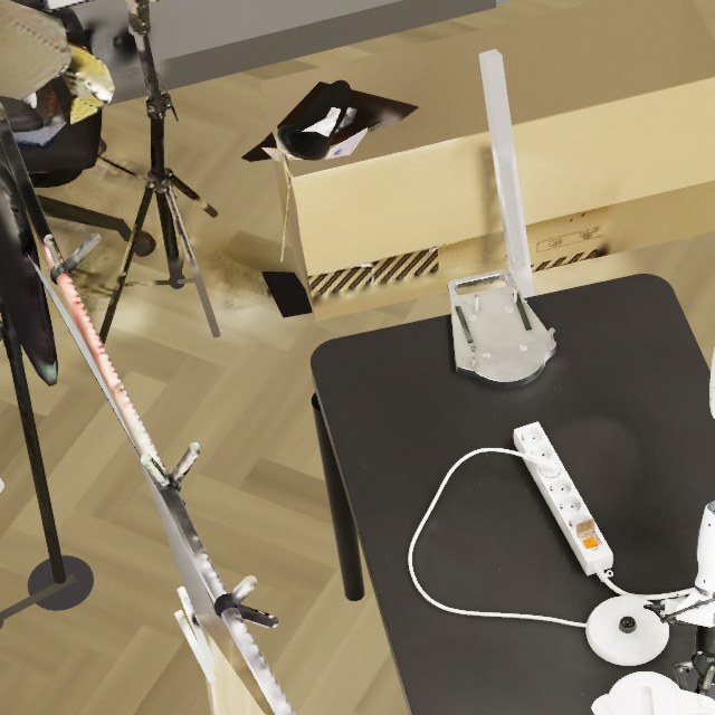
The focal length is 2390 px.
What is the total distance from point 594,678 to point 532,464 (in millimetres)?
436

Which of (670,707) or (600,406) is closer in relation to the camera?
(670,707)

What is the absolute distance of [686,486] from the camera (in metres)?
4.173

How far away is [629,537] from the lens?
410.7 cm

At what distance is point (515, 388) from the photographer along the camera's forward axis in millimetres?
4350

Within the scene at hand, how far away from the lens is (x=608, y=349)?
439.8 centimetres

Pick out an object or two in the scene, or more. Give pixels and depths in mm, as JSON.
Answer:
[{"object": "metal plate", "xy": [516, 339], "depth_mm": 4402}, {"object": "white power strip", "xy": [596, 547], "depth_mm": 4052}]

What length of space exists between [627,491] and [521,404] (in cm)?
27.2

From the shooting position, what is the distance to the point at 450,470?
4.163m

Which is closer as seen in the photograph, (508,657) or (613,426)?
(508,657)

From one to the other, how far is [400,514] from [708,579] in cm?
68.1

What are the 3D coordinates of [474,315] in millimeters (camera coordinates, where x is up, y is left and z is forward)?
(78, -217, 4448)

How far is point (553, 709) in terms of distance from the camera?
12.748ft

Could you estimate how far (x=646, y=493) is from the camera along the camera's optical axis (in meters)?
4.169

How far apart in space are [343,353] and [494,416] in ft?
1.051

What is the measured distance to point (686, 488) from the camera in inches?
164.18

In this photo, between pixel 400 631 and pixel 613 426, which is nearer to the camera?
pixel 400 631

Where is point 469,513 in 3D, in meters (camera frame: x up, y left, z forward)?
(-0.271, -0.196, 4.165)
